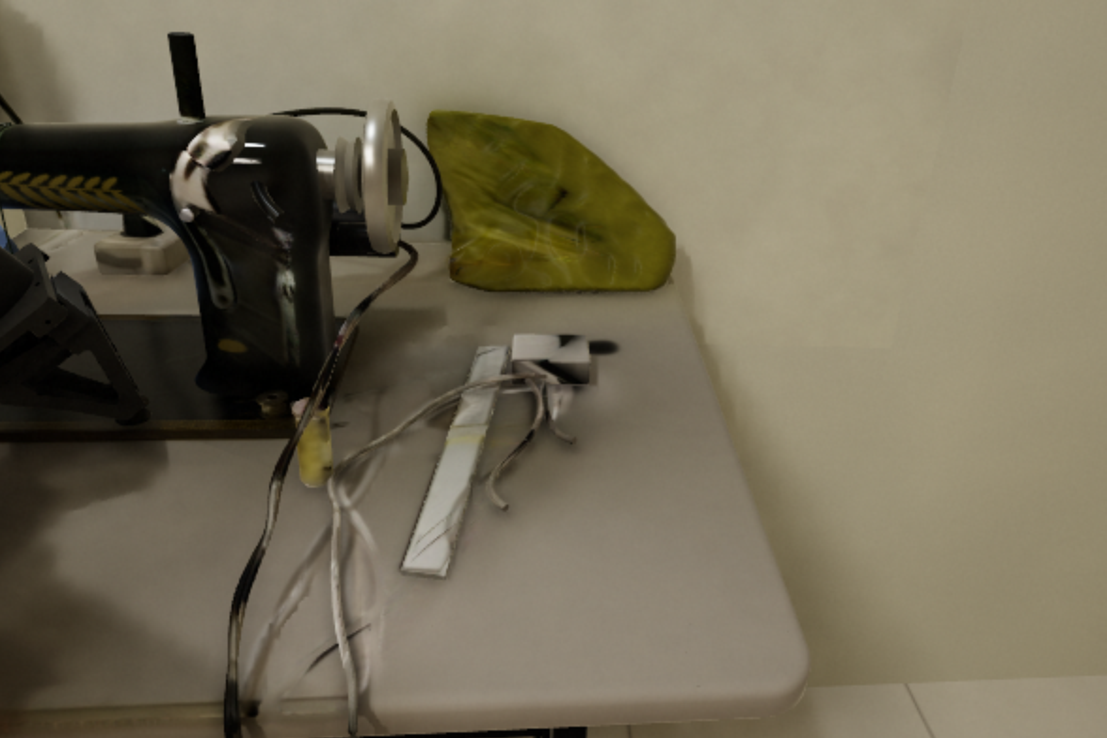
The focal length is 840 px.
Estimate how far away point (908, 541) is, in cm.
120.6
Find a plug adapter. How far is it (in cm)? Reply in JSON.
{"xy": [548, 358], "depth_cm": 66.0}
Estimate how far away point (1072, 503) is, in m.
1.21
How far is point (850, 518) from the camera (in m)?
1.17
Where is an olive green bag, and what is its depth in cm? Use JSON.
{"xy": [520, 234], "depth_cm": 84.7}
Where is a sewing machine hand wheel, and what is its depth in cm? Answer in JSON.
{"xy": [352, 166], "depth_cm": 56.8}
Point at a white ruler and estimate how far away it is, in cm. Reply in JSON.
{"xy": [443, 499], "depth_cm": 52.2}
